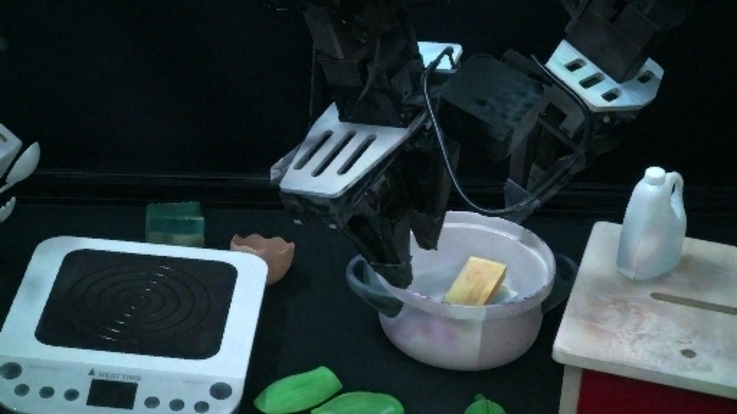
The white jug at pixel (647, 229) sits 1.1 m from the camera.
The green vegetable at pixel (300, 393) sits 1.2 m from the camera.
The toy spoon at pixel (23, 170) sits 1.3 m from the camera.
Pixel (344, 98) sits 1.1 m from the camera.
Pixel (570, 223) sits 1.4 m from the camera.
